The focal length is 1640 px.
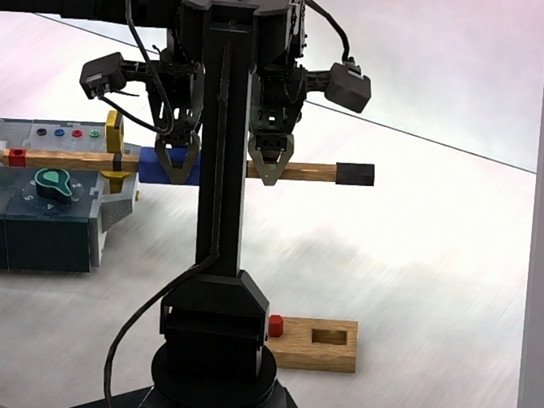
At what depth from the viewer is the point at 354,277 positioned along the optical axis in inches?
79.71

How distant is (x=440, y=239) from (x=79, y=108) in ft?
1.877

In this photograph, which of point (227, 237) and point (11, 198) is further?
point (11, 198)

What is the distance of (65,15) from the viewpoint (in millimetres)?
1746

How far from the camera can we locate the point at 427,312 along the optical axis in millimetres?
1971

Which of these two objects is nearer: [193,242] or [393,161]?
[193,242]

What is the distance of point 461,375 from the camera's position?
188.2 centimetres

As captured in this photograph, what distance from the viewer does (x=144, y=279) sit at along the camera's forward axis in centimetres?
201.3

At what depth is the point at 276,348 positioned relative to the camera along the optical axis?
187.3 cm

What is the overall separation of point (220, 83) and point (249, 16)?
0.066 meters

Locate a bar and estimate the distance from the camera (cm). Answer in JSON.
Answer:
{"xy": [50, 160], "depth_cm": 193.7}

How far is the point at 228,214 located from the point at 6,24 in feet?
3.614

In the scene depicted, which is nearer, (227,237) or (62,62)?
(227,237)

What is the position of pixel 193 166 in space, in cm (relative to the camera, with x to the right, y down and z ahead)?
(-9.2, -4.4, 192.1)

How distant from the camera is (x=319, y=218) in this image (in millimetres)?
2122

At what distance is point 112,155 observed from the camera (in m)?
1.943

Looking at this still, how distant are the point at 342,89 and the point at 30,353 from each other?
1.551 ft

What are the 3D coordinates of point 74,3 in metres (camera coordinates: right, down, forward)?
(-0.211, -0.213, 1.741)
